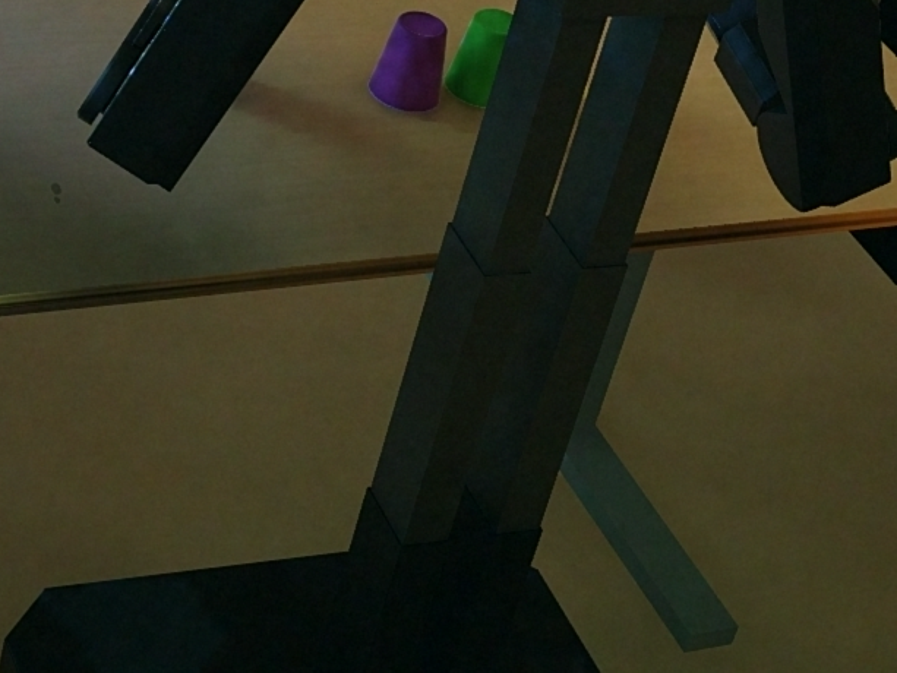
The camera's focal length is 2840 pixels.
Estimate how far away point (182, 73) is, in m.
2.345
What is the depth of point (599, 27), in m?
2.246
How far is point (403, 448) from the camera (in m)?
2.513
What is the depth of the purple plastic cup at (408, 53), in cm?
286.8
